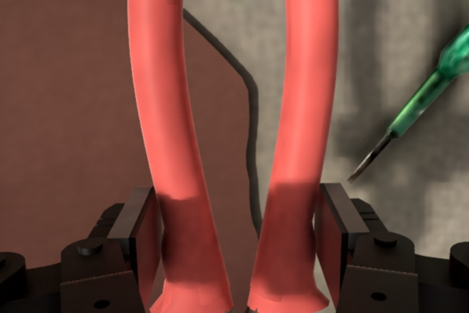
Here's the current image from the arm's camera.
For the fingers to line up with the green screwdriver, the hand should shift 11 cm right.
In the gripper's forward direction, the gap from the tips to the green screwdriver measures 10 cm.
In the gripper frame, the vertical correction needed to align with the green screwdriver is 5 cm up.
